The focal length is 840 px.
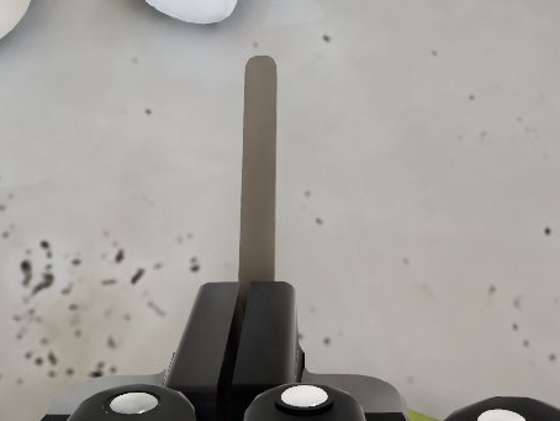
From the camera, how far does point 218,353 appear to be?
0.098m

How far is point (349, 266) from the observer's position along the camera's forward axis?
20.1 cm

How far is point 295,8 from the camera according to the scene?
9.26 inches

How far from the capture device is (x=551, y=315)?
7.64 inches

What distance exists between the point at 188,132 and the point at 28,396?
0.248ft

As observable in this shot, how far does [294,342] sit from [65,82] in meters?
0.144

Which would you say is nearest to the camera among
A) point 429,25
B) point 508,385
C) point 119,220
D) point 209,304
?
point 209,304

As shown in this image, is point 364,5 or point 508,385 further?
point 364,5

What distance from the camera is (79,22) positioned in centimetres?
23.5

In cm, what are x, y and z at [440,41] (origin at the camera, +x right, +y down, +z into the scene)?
(4.4, -4.6, 22.9)

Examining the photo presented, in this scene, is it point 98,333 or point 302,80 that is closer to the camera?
point 98,333

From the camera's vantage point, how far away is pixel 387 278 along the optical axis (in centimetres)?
19.9

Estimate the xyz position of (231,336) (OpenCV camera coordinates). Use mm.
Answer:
(-6, 16, 107)

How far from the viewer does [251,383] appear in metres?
0.090

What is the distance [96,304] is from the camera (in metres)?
0.199

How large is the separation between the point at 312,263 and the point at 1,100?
0.308ft

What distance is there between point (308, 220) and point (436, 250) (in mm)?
32

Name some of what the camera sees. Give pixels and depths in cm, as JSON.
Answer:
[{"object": "wooden coffee stirrer", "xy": [258, 104], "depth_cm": 15.0}]
